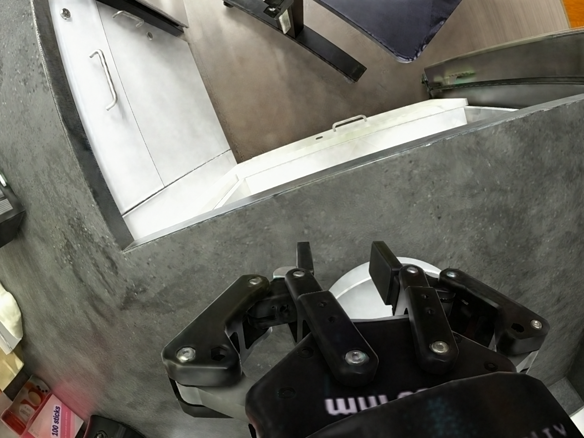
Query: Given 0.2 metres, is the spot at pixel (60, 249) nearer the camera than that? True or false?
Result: False
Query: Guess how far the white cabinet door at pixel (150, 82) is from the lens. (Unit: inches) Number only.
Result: 22
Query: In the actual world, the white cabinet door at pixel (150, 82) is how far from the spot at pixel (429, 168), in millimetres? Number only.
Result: 596
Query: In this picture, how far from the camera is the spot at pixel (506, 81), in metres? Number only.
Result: 0.50
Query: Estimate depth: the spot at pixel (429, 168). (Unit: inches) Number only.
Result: 11
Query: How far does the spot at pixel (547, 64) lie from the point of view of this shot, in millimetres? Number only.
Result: 342
